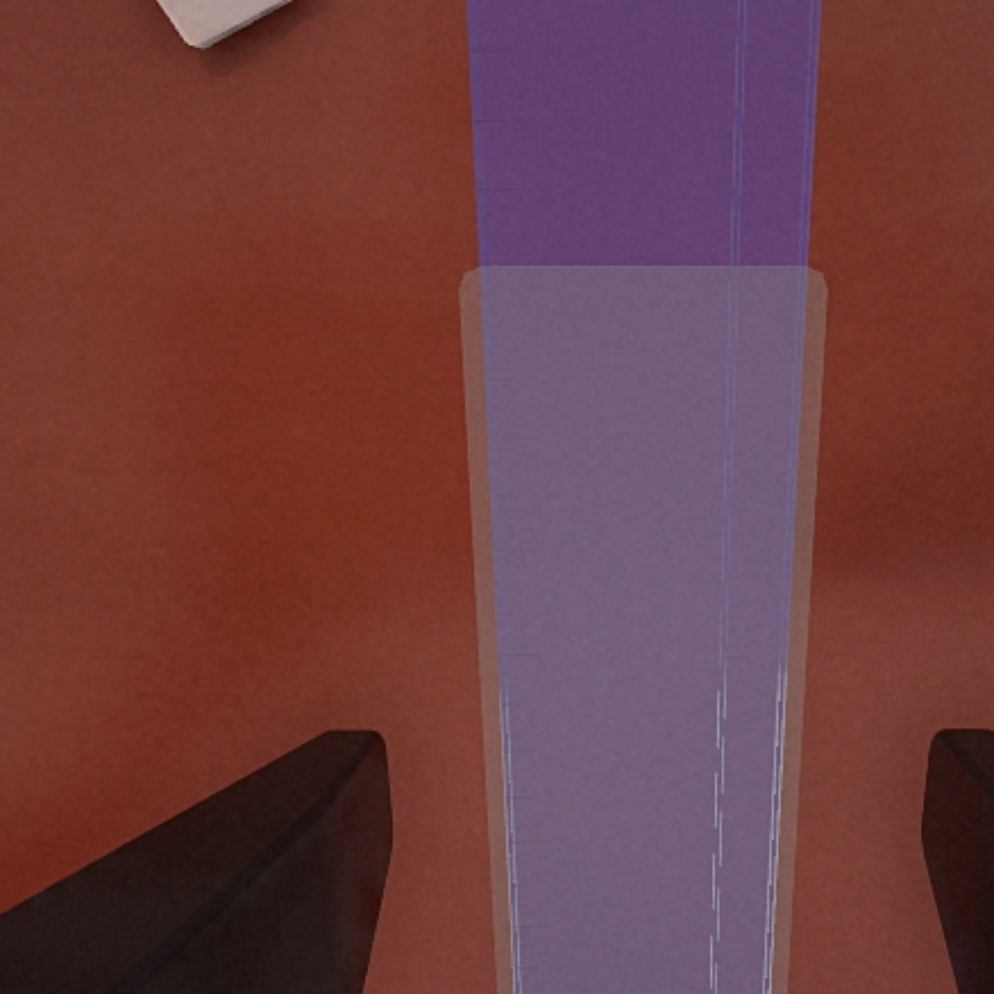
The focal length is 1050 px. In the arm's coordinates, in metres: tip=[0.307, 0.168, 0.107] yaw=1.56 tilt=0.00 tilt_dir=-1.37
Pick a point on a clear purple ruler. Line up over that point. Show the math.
Clear purple ruler: pixel (627, 278)
Where the gripper would land: (653, 661)
Offset right in the picture: about -0.002 m
Offset up in the picture: about 0.037 m
Picture right, in the arm's axes = (cos(yaw), sin(yaw)) = (cos(1.56), sin(1.56)) = (0.011, 1.000)
Picture up, in the arm's axes = (-sin(yaw), cos(yaw)) = (-1.000, 0.011)
Move = offset right * picture right + offset up * picture up = -0.002 * (0.011, 1.000) + 0.037 * (-1.000, 0.011) = (-0.037, -0.002) m
Target = tip + move = (0.307, 0.168) + (-0.037, -0.002) = (0.270, 0.166) m
Distance to move = sqrt((-0.037)^2 + (-0.002)^2) = 0.037 m
Lined up before moving (within 0.02 m)? 0.037 >= 0.02, so no
